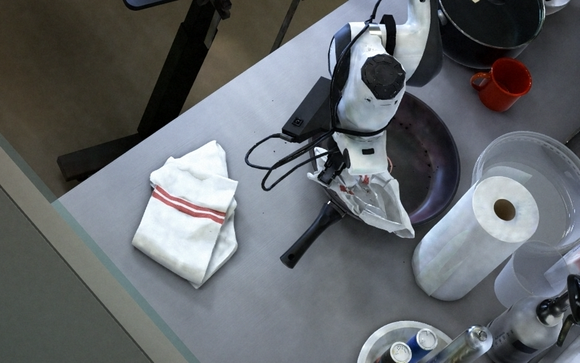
Question: Find the depth of the spot at pixel (x=266, y=106).
Answer: About 7.9 ft from the camera.

Question: which is deeper the folded white red striped towel located at (x=173, y=234) or the spot at pixel (x=76, y=49)
Answer: The spot at pixel (x=76, y=49) is further.

Question: what is distance of the red mug located at (x=503, y=92) to the camera
Answer: The depth is 8.2 ft.

Question: How much distance separates the camera from the white paper towel roll located at (x=504, y=228)?
Answer: Its depth is about 6.9 ft.

Question: Can you tell how far the spot at pixel (x=293, y=252) is from the camera?
Answer: Around 7.1 ft.

Question: Give me the depth of the spot at pixel (x=251, y=319).
Answer: Roughly 7.2 ft from the viewpoint.

Question: What's the distance from my viewpoint to the spot at pixel (x=453, y=269)?
Answer: The camera is 7.3 ft from the spot at pixel (x=453, y=269).

